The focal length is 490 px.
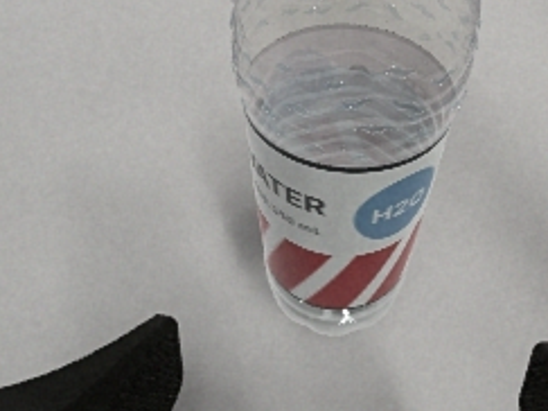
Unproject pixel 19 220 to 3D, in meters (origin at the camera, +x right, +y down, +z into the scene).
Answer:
(-0.156, 0.012, 0.276)

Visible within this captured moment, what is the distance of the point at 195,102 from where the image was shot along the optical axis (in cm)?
32.4

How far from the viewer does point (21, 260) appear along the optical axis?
0.854 feet

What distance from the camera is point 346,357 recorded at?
221 millimetres

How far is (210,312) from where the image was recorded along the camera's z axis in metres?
0.239

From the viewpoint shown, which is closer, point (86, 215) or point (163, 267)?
point (163, 267)

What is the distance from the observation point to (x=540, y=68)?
331mm

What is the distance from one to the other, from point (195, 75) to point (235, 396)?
0.721ft

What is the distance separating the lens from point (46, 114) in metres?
0.328

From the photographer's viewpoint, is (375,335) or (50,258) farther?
(50,258)

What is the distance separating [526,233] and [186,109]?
0.225 meters

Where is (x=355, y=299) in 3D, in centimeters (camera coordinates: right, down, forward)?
(3.0, 3.6, 18.7)

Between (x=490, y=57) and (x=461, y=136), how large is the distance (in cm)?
9.5

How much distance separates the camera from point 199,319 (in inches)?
9.33

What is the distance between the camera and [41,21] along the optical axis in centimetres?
40.1

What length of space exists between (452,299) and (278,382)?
0.094 metres

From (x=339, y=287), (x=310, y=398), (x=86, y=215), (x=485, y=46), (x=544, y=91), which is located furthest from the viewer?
(x=485, y=46)

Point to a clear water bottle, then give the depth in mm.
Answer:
(364, 66), 95 mm
